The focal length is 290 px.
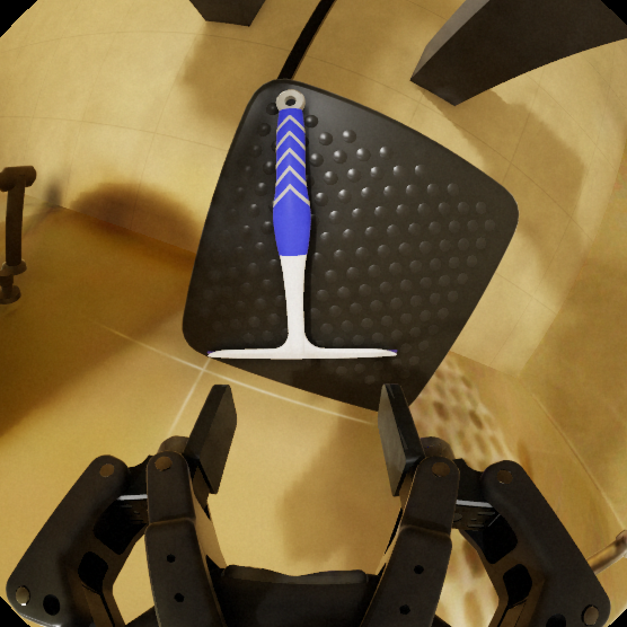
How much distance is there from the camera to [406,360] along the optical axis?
29.7 centimetres

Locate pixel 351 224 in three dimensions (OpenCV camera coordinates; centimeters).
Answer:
(3.2, -7.6, 24.1)

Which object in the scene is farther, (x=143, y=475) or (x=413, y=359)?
(x=413, y=359)

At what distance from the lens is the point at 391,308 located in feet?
0.893

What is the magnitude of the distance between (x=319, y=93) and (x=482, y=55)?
400 millimetres

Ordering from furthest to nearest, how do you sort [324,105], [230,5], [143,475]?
[230,5] > [324,105] > [143,475]

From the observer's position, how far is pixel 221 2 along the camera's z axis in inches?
14.19

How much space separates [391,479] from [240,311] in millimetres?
223

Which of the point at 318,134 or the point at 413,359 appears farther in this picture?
the point at 413,359

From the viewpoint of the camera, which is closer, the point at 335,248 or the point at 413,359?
the point at 335,248

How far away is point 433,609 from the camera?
0.029m

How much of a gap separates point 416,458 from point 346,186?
0.701ft

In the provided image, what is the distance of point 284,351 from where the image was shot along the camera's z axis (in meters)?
0.267

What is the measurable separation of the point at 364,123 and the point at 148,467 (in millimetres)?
258

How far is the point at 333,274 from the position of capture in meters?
0.259

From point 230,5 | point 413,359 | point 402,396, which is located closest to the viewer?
point 402,396

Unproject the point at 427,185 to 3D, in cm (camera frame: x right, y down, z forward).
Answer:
(9.9, -11.1, 22.3)

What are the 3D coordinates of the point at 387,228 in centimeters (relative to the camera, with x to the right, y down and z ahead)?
(6.4, -7.4, 24.1)

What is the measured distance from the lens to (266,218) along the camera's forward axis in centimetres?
24.0

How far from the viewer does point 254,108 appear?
0.653ft

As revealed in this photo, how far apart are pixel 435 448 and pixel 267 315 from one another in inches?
8.70

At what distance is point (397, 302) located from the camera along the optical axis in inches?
10.58

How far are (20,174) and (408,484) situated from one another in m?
0.614
